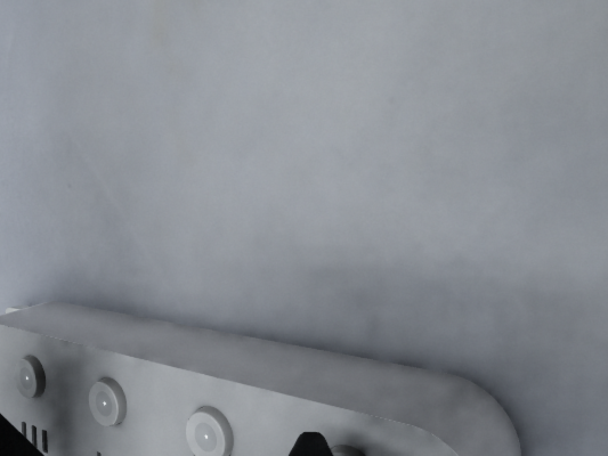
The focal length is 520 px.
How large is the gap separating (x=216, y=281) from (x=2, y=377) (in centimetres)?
9.3

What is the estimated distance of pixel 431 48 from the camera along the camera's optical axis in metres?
0.13

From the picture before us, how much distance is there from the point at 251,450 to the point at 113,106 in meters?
0.14

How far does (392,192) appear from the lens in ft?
0.46

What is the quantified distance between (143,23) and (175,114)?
37mm

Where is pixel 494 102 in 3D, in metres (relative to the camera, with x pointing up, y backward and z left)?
(0.031, -0.125, -0.047)

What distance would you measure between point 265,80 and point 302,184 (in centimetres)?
3.5

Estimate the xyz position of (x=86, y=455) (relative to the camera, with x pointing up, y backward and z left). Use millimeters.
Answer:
(-75, -171, 72)

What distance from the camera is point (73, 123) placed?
0.694 feet

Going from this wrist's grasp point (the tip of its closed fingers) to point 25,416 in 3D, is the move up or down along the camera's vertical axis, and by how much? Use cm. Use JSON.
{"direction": "down", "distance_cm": 2.0}

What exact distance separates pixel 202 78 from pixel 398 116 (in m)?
0.07

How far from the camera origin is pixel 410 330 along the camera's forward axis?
14.0cm

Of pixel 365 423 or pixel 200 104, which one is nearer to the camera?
pixel 365 423

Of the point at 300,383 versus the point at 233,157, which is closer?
the point at 300,383

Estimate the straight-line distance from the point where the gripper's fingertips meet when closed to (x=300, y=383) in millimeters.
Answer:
25

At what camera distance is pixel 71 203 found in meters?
0.22

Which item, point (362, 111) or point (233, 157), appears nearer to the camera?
point (362, 111)

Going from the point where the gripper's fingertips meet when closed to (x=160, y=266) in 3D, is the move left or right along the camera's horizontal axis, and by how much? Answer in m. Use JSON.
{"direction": "left", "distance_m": 0.054}

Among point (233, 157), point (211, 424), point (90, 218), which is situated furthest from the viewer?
point (90, 218)

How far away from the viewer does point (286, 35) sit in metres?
0.15

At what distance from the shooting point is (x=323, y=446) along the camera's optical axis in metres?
0.10

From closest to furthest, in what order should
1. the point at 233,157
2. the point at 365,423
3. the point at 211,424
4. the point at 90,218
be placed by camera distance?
the point at 365,423 < the point at 211,424 < the point at 233,157 < the point at 90,218

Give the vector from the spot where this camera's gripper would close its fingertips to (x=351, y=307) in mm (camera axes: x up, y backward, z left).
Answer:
(25, -41, -12)

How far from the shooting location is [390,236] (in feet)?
0.47

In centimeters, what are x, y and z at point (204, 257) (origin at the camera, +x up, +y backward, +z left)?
(-1.0, -17.9, 3.4)

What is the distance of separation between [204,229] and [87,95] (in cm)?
7.9

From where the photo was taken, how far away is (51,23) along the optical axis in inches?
8.44
